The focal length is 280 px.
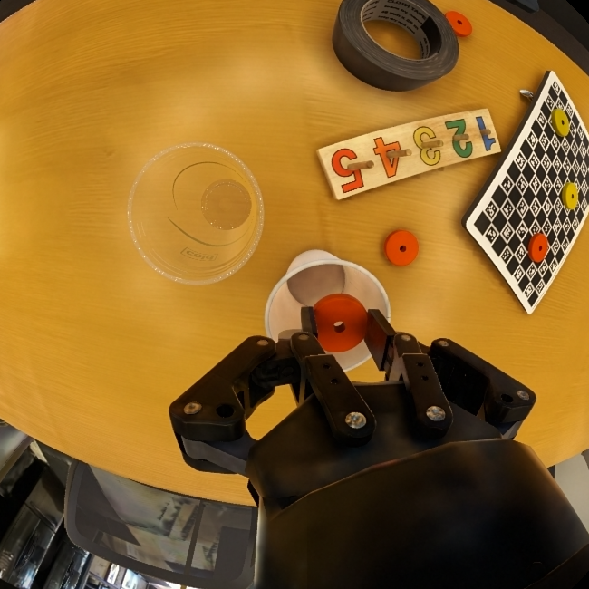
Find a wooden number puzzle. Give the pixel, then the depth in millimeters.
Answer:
(394, 161), 244 millimeters

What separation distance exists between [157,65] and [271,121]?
0.15 m

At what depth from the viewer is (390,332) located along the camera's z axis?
138mm

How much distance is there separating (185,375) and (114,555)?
0.55m

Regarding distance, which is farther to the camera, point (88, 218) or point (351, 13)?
point (88, 218)

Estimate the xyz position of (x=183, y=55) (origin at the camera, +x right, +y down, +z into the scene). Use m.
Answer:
(-0.114, -0.253, 0.206)

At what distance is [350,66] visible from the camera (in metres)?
0.21

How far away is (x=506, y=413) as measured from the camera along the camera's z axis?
76 millimetres

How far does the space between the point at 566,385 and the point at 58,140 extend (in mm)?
966

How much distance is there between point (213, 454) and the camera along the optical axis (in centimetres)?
7.4

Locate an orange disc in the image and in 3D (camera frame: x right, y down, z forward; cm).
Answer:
[407, 239], at (11.6, -5.6, 27.2)

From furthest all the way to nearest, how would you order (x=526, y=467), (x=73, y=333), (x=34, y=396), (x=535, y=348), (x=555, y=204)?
(x=34, y=396) > (x=535, y=348) > (x=73, y=333) > (x=555, y=204) > (x=526, y=467)

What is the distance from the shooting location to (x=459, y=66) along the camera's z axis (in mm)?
209

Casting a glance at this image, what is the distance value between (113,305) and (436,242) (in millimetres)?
388

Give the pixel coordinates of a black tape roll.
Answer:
[356, 46]

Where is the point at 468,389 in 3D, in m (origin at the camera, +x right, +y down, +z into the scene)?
(0.078, 0.042, 0.104)

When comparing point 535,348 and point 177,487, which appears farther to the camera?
point 177,487

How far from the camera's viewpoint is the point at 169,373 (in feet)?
1.10

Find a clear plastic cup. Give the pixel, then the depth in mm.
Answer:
(191,232), 235 mm

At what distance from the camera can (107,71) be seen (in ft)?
0.66

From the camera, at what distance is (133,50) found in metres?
0.20
